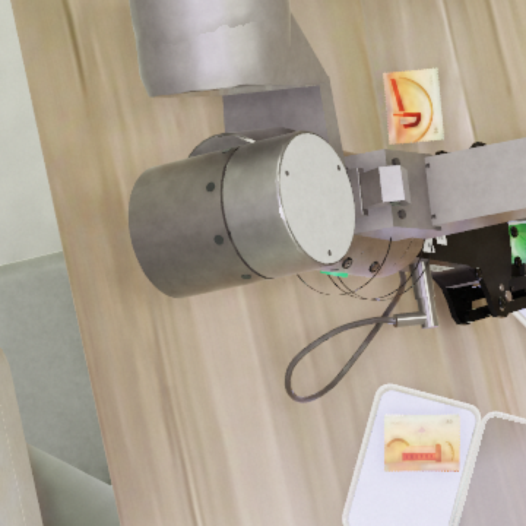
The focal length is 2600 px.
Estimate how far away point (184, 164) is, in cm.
113.8
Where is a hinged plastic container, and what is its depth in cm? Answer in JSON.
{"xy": [513, 471], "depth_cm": 138.0}
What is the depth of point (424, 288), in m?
1.257
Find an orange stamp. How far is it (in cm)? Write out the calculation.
Pixel: (409, 111)
Opposite edges: (410, 71), (416, 141)
Apparent size = √((416 − 410)² + (141 − 71)²) = 70 px
Actual size ≈ 3.9 cm
Depth = focal length × actual size / apparent size = 2600 × 3.9 / 70 = 144.9 cm
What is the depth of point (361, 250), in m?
1.196
